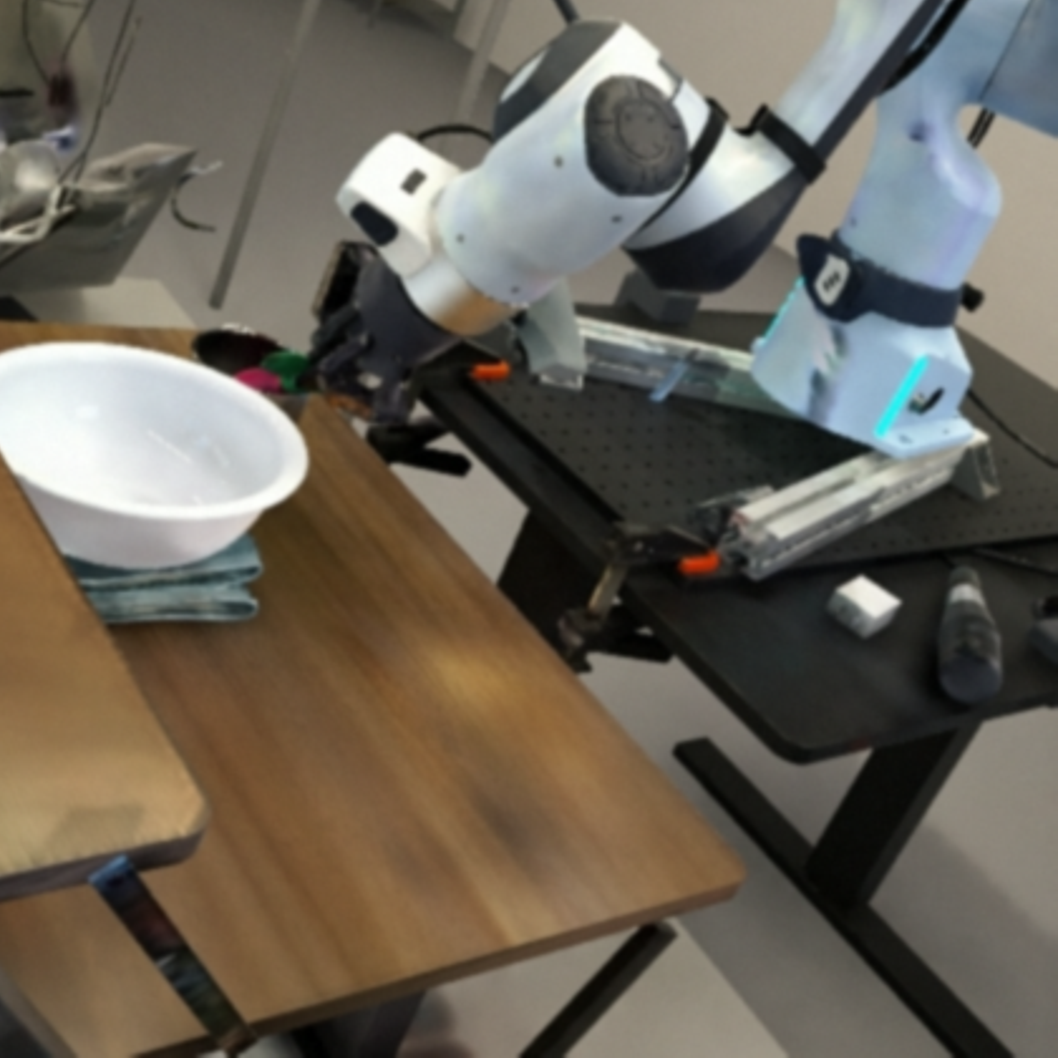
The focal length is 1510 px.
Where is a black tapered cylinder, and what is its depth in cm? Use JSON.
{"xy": [963, 633], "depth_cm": 108.3}
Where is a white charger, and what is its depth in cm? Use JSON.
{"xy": [847, 605], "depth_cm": 111.6}
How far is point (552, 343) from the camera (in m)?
0.952
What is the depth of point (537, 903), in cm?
79.7
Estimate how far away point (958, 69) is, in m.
1.166
